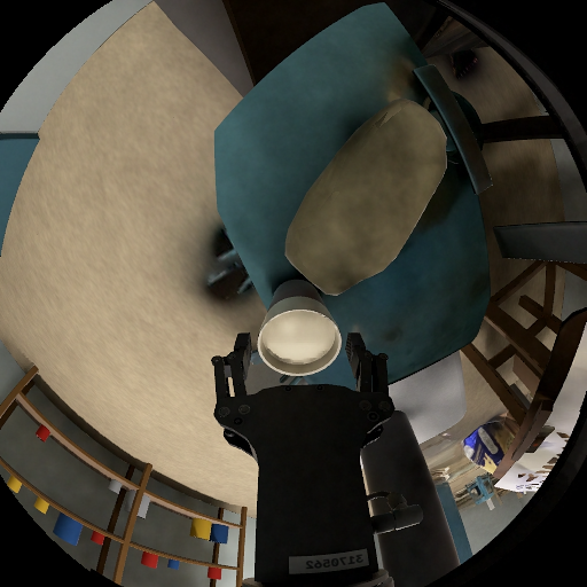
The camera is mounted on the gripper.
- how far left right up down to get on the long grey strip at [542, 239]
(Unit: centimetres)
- Move 25.1cm right and 9.3cm up to align with the long grey strip at [542, 239].
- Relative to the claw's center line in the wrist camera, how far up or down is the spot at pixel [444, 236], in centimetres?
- 6.3cm up.
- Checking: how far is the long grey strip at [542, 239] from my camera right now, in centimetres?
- Looks like 14.2cm.
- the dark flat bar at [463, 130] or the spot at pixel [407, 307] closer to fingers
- The nearer one: the spot at pixel [407, 307].
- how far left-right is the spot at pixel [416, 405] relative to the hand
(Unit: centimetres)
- My estimate is 27.8cm right.
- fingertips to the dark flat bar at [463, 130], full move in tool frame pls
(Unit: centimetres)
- Measured from the fingertips in the gripper's frame, the dark flat bar at [463, 130] lies 14.2cm right, 17.1cm up and 4.4cm forward.
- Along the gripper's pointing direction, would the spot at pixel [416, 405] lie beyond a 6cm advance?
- Yes.
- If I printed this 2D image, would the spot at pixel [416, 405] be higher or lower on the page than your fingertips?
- In the 2D image, the spot at pixel [416, 405] appears lower than the fingertips.
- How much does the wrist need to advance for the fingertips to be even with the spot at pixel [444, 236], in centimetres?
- Close to 7.4cm.
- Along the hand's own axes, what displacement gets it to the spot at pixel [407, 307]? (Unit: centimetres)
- Using the gripper's own axes, the move from the fingertips to the spot at pixel [407, 307] is 12.6cm right, 2.0cm down and 6.9cm forward.
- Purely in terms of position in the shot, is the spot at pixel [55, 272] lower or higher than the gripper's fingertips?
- The spot at pixel [55, 272] is higher in the shot.
